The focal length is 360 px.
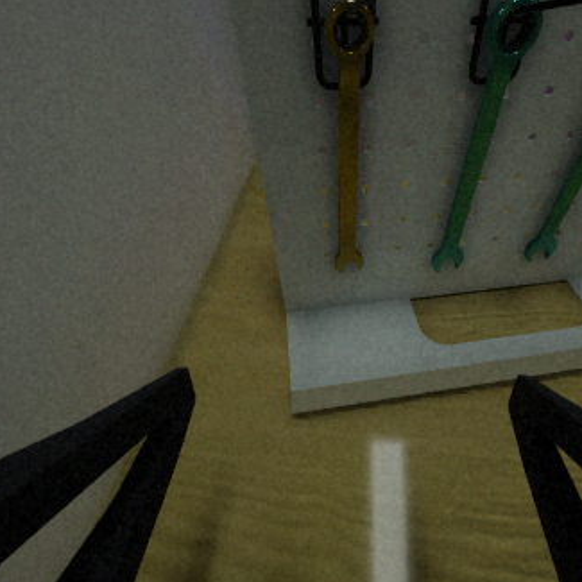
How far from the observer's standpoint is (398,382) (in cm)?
24.1

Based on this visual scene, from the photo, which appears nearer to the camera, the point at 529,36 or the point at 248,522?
the point at 529,36

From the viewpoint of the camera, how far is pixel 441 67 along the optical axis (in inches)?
6.59

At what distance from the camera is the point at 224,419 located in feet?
0.814

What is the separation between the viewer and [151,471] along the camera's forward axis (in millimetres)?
101

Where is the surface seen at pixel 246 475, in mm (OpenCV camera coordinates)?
(-20, 111, 224)

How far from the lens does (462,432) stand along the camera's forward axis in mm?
216

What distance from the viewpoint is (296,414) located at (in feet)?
0.795

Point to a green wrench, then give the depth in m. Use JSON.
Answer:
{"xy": [448, 251], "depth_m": 0.244}

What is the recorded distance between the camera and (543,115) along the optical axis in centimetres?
18.1

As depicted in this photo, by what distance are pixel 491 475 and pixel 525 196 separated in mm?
185

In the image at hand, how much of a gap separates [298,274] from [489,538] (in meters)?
0.199

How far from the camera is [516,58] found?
151mm

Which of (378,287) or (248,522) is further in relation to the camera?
(378,287)

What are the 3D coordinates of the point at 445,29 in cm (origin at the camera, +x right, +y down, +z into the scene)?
(7.7, -12.5, 15.6)

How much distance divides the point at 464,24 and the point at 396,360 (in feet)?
0.675

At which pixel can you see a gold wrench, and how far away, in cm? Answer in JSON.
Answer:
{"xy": [350, 94], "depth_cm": 16.9}

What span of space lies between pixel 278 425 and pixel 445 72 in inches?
9.03
